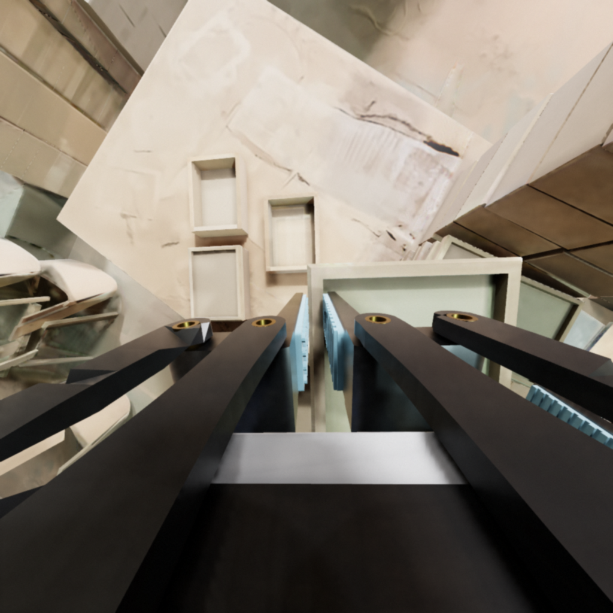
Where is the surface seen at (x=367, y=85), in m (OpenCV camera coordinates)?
(0.146, -0.533, 0.439)

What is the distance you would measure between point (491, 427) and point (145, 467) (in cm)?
3.0

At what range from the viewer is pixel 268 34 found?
1.490ft

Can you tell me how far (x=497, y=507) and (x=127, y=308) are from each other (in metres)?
1.904

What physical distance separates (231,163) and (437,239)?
1.677ft

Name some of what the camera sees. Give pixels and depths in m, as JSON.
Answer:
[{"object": "rectangular framed panel", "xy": [209, 269], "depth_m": 0.436}, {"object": "box", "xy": [516, 196], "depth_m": 0.229}, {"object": "open tray", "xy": [226, 191], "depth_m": 0.468}]

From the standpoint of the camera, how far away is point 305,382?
2.43 inches

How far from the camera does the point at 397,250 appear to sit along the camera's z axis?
44.4 cm

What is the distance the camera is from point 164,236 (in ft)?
1.619

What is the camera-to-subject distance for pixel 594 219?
209 mm

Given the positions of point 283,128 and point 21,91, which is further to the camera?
point 21,91

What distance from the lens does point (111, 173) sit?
0.501 m

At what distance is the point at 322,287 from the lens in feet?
0.376

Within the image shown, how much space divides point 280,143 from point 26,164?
1651 millimetres

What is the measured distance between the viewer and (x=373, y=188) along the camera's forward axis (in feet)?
1.459

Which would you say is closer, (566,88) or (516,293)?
(516,293)

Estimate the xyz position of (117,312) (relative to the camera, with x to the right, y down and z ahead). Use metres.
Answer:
(-1.415, 0.047, 1.364)

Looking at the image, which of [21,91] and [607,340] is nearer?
[607,340]
